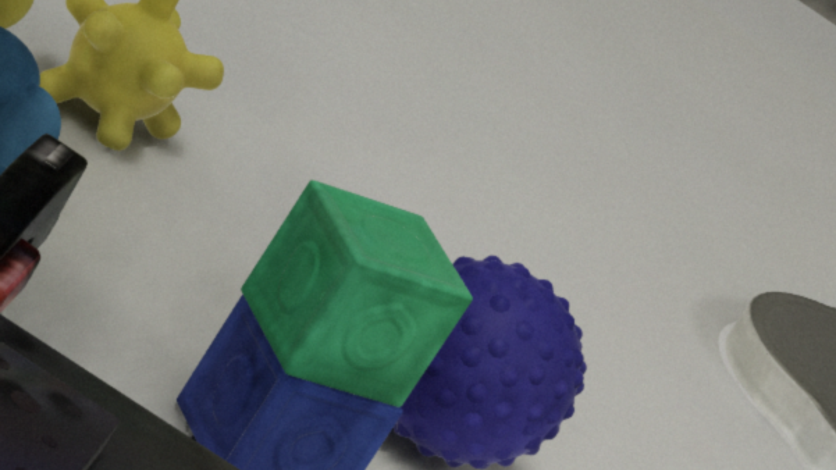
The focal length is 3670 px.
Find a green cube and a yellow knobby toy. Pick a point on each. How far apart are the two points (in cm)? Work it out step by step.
Green cube: pixel (377, 289), depth ≈ 133.0 cm
Yellow knobby toy: pixel (120, 73), depth ≈ 154.5 cm
Offset in the image plane ≈ 15.0 cm
Depth offset = 154.5 - 133.0 = 21.5 cm
Distance = √(offset in the image plane² + depth offset²) = √(15.0² + 21.5²) = 26.2 cm
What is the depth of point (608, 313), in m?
1.72
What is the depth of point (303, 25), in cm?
181.2
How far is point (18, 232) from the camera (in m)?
1.09
